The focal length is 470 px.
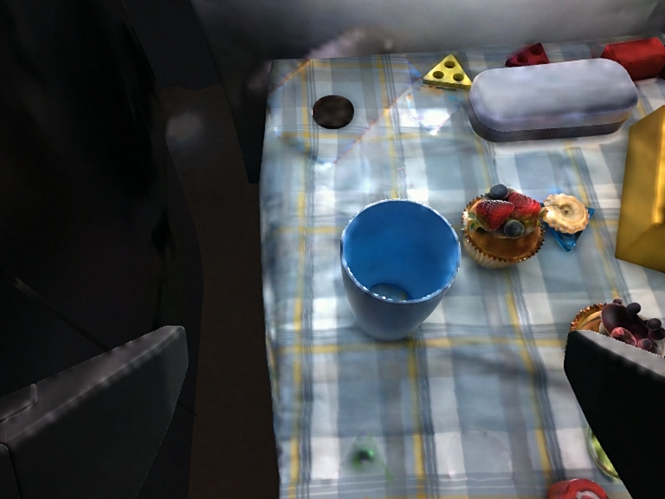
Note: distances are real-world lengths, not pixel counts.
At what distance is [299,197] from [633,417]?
38.4 centimetres

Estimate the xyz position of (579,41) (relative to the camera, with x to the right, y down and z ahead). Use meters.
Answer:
(0.290, -0.244, 0.553)

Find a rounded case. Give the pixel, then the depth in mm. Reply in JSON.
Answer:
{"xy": [578, 87], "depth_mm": 463}

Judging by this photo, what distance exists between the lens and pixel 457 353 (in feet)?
1.209

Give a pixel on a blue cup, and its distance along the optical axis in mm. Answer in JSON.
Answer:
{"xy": [391, 234], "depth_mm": 353}

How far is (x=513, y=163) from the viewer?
1.530 ft

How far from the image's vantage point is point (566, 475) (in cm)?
33.1

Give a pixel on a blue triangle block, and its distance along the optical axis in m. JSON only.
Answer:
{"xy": [561, 238], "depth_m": 0.417}

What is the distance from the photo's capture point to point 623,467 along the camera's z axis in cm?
8.8

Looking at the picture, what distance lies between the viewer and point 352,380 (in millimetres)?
365

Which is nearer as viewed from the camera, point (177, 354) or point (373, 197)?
point (177, 354)

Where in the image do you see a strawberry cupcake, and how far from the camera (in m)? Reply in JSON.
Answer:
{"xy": [500, 212], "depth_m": 0.357}

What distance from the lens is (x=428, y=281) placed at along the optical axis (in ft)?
1.196

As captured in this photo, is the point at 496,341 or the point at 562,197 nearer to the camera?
the point at 496,341

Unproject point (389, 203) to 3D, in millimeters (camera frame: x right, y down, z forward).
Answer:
(38, -31, 320)

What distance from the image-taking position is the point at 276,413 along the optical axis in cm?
35.4

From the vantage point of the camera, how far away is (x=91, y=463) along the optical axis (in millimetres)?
72

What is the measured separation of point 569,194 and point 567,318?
12.8 centimetres

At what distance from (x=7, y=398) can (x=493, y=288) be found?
1.245ft

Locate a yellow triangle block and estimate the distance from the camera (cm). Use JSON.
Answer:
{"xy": [455, 73], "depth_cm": 52.1}

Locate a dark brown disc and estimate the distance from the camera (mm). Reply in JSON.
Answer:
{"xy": [337, 114], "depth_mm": 496}

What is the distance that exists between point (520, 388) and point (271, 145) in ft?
1.052

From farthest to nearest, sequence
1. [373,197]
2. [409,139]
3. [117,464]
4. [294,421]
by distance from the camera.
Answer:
1. [409,139]
2. [373,197]
3. [294,421]
4. [117,464]
